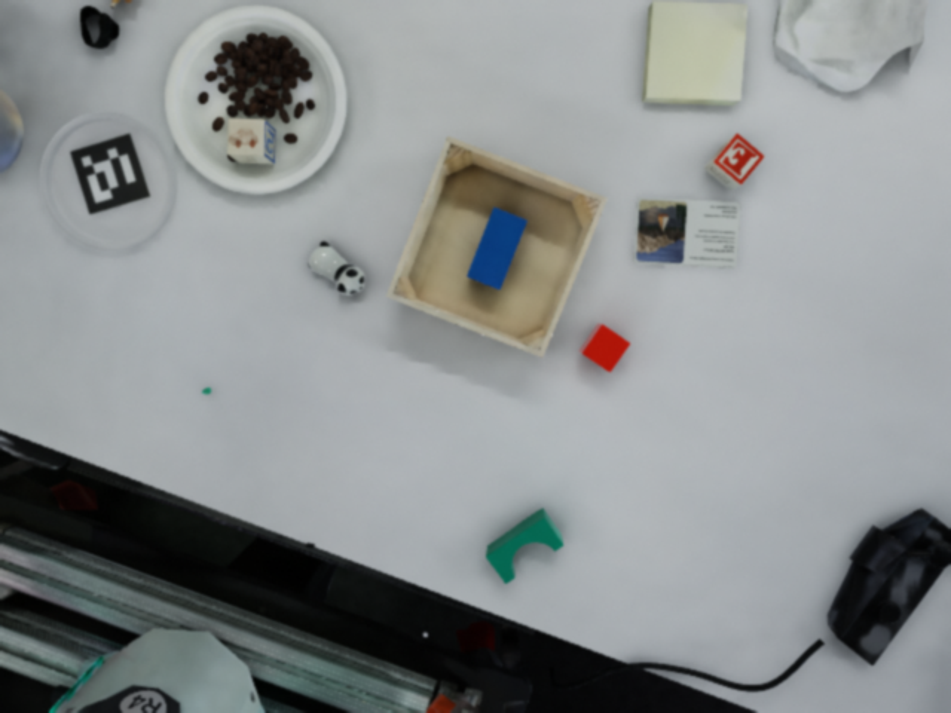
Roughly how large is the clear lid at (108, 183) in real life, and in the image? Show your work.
Actual size: about 11.7 cm
Opposite edges: (108, 111), (108, 252)
Size in pixels = 252 - 111 = 141 px
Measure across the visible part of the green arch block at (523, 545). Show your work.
Actual size: about 6.3 cm
Opposite edges: (493, 566), (555, 525)
Size in pixels = sqrt((555 - 493)^2 + (566 - 525)^2) = 74 px
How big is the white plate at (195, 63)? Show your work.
Actual size: about 15.2 cm
Opposite edges: (255, 5), (255, 194)
Size in pixels = 194 - 5 = 189 px
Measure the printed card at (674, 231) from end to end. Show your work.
Actual size: about 8.7 cm
Opposite edges: (634, 229), (738, 235)
Size in pixels = sqrt((738 - 634)^2 + (235 - 229)^2) = 104 px
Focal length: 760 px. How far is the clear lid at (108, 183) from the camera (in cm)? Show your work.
Depth = focal length * actual size / size in pixels = 760 * 11.7 / 141 = 63.1 cm
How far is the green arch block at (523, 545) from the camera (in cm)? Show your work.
Depth = focal length * actual size / size in pixels = 760 * 6.3 / 74 = 64.7 cm
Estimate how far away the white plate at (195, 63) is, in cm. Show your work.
Depth = focal length * actual size / size in pixels = 760 * 15.2 / 189 = 61.1 cm
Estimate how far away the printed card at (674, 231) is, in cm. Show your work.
Depth = focal length * actual size / size in pixels = 760 * 8.7 / 104 = 63.6 cm
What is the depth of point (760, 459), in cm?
65.9
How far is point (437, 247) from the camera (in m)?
0.647
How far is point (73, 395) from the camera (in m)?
0.672
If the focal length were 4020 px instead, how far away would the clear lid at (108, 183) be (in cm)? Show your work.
Depth = focal length * actual size / size in pixels = 4020 * 11.7 / 141 = 333.6 cm
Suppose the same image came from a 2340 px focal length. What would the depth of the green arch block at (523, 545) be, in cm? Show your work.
Depth = focal length * actual size / size in pixels = 2340 * 6.3 / 74 = 199.2 cm
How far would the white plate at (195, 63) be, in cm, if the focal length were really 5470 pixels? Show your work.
Depth = focal length * actual size / size in pixels = 5470 * 15.2 / 189 = 439.9 cm
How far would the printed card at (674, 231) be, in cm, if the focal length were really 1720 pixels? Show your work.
Depth = focal length * actual size / size in pixels = 1720 * 8.7 / 104 = 143.9 cm
